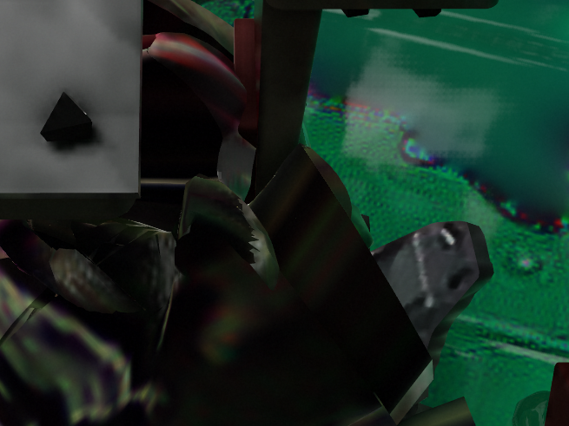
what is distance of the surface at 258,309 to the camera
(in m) about 0.104 meters
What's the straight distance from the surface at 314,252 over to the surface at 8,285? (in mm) about 40 millimeters
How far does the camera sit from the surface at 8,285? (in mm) about 108 millimeters
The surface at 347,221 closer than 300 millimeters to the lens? yes
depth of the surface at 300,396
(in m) about 0.105 meters
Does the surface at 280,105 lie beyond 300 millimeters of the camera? no
